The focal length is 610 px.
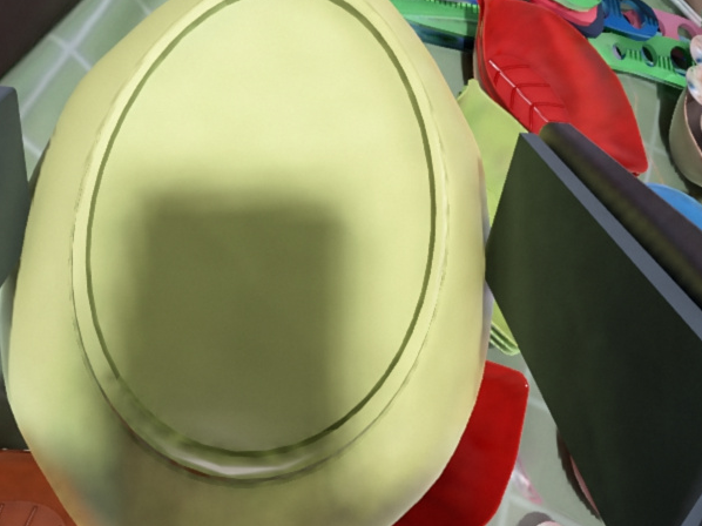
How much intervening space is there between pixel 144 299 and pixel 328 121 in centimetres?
3.0

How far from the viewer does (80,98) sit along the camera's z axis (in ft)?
0.255

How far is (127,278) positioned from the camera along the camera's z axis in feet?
0.214

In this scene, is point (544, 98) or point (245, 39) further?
point (544, 98)

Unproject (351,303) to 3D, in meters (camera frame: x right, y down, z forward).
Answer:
(0.000, 0.004, 0.070)

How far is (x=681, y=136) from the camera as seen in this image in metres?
0.351

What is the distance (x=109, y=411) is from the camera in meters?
0.062

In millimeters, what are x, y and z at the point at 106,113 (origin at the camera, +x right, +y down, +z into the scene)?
(-29, -18, 69)

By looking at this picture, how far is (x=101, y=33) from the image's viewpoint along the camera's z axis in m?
0.234

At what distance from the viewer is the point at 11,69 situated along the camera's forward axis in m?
0.210

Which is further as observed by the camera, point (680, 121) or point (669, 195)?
point (680, 121)

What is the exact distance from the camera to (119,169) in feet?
0.221

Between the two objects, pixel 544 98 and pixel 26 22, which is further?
pixel 544 98

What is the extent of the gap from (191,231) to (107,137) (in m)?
0.015

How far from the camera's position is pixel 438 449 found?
3.24 inches

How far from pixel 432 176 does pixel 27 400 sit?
57 mm

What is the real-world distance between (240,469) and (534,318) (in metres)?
0.035
